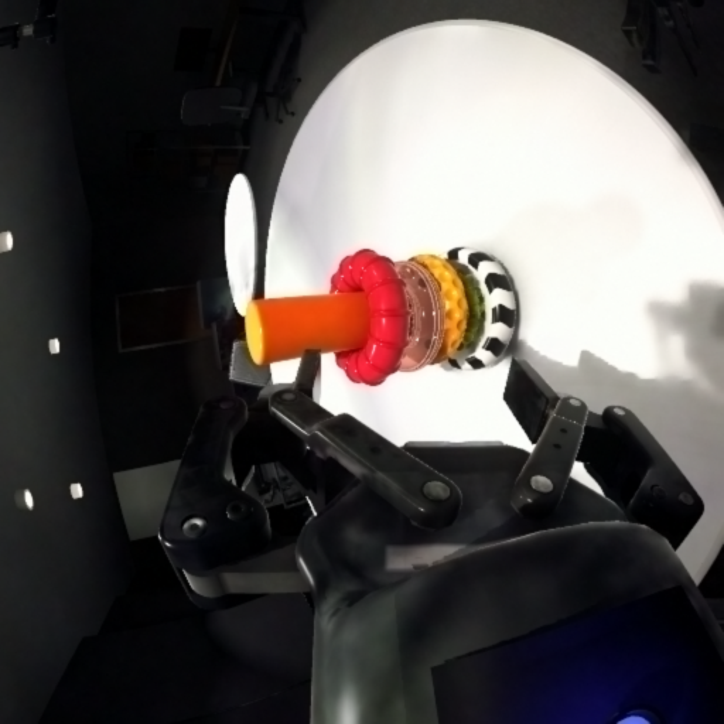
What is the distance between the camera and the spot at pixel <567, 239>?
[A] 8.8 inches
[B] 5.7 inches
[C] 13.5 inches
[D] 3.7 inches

[A]

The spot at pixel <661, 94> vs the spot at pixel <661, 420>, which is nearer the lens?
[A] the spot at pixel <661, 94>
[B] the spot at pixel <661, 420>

[B]

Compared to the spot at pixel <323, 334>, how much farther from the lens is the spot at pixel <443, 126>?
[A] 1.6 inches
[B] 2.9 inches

[B]

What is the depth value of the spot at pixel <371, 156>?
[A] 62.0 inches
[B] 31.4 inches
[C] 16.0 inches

[C]

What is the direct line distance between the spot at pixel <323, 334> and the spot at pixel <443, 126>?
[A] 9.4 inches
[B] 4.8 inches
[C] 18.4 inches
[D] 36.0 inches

[A]

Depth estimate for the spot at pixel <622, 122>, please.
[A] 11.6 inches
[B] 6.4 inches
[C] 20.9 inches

[B]

